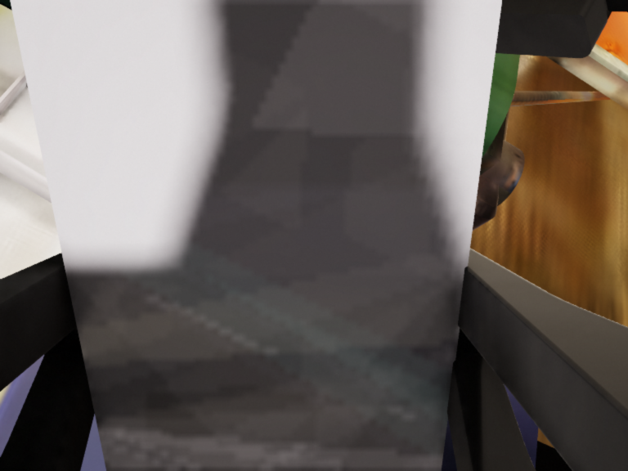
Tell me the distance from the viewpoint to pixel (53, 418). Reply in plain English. 10.0 cm from the camera.
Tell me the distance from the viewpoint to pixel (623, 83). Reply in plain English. 56.2 cm from the camera.
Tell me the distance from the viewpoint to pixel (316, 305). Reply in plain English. 10.0 cm from the camera.
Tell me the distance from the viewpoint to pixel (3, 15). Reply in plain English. 41.2 cm from the camera.
